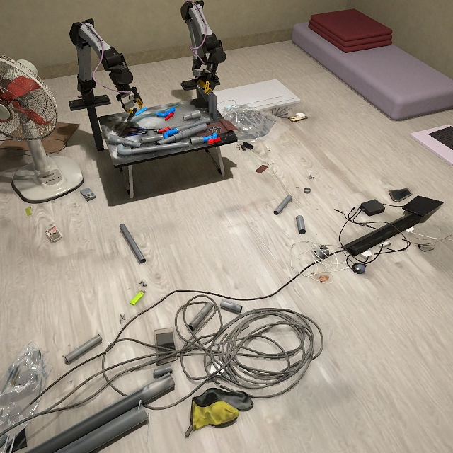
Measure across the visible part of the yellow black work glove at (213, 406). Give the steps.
True span ≈ 19.9 cm
Edges: (190, 415), (248, 395)
Apparent span = √((248 - 190)² + (415 - 395)²) = 61 px
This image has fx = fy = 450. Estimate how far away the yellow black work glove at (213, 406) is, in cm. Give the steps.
Depth = focal length · true span / apparent span = 450 · 19.9 / 61 = 146.8 cm
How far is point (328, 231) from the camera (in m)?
2.080
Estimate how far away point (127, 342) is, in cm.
165.9
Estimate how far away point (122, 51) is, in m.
3.327
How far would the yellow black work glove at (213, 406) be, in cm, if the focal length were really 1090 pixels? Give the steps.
Depth = focal length · true span / apparent span = 1090 · 19.9 / 61 = 355.6 cm
